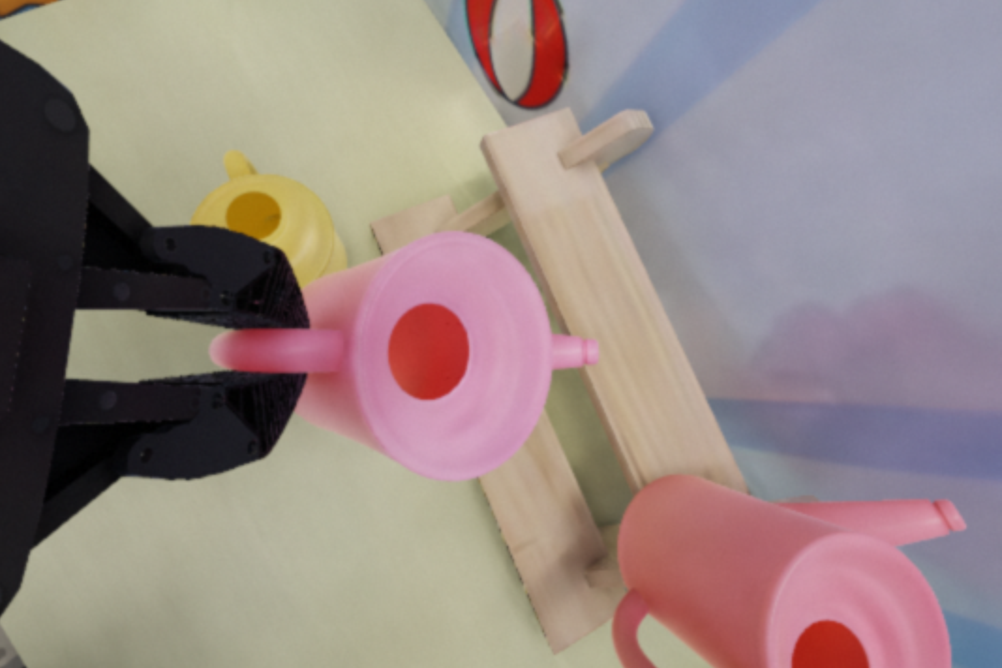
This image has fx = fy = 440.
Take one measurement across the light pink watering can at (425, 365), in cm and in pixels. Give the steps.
True span ≈ 12.1 cm
Edges: (326, 275), (517, 448)
Span in the image = √((517 - 326)² + (448 - 275)²) = 258 px
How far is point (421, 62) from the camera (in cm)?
47.5
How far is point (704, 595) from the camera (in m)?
0.221
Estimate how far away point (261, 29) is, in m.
0.449
